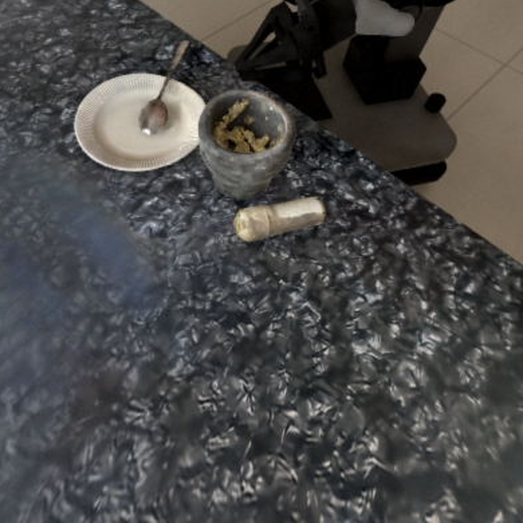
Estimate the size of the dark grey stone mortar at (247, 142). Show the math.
True size ≈ 12.4 cm
Opposite edges: (247, 90), (247, 198)
Size in the image = 198 - 90 = 108 px
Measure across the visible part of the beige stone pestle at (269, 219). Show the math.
True size ≈ 10.7 cm
Opposite edges: (234, 227), (324, 207)
Size in the image = √((324 - 234)² + (227 - 207)²) = 92 px
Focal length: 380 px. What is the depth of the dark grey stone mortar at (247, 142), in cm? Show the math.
Distance = focal length × true size / size in the image = 380 × 12.4 / 108 = 43.6 cm
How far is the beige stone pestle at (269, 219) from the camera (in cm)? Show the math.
Distance = focal length × true size / size in the image = 380 × 10.7 / 92 = 44.2 cm
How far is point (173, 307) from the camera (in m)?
0.418
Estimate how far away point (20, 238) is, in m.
0.455
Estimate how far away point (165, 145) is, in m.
0.523
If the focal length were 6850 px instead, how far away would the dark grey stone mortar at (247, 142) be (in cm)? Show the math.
Distance = focal length × true size / size in the image = 6850 × 12.4 / 108 = 786.5 cm
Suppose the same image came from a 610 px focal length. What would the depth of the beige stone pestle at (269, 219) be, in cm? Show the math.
Distance = focal length × true size / size in the image = 610 × 10.7 / 92 = 70.9 cm
